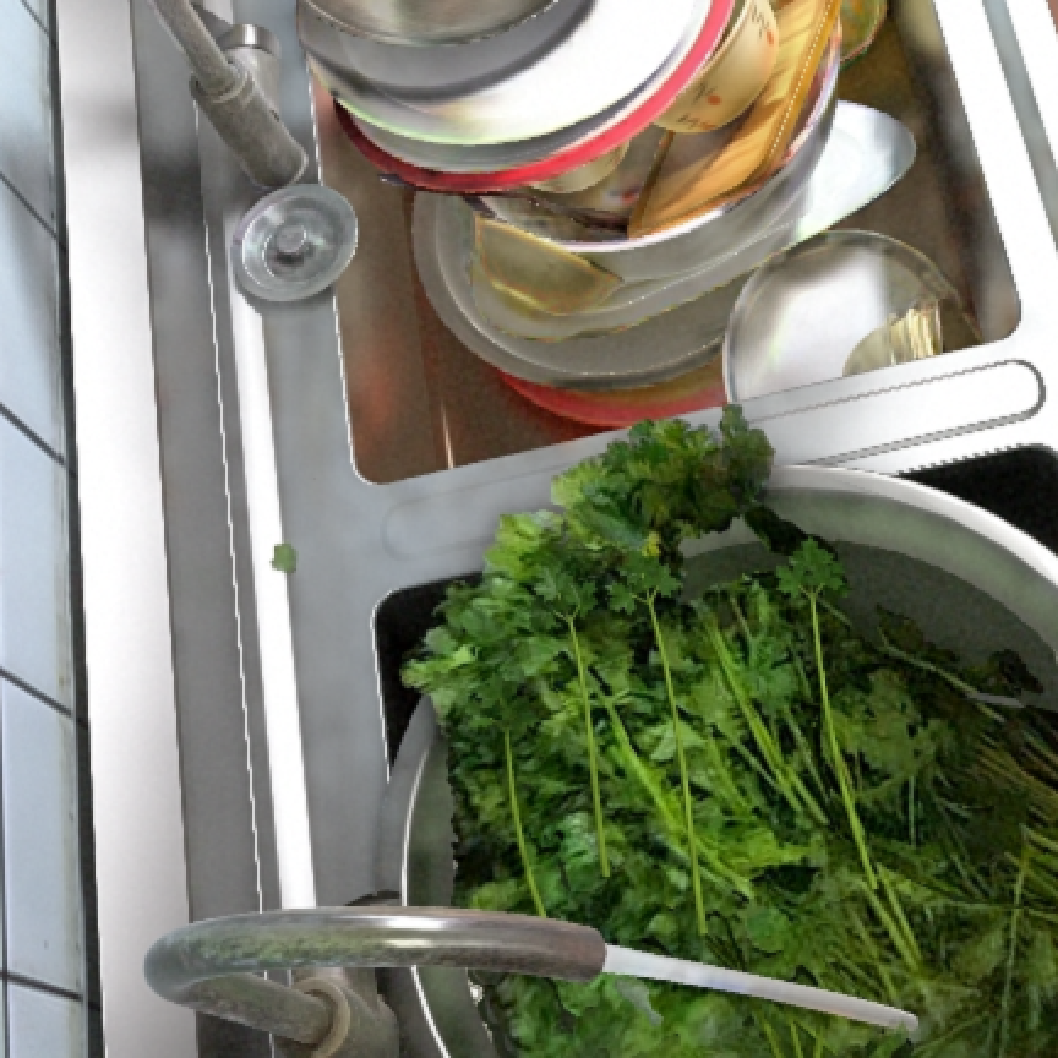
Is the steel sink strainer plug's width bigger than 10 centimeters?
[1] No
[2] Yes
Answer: [1]
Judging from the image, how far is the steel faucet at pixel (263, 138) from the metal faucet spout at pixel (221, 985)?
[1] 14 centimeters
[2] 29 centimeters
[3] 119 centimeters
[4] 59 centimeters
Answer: [4]
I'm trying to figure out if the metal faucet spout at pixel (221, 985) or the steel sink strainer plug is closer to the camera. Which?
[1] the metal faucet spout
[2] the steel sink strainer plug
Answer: [1]
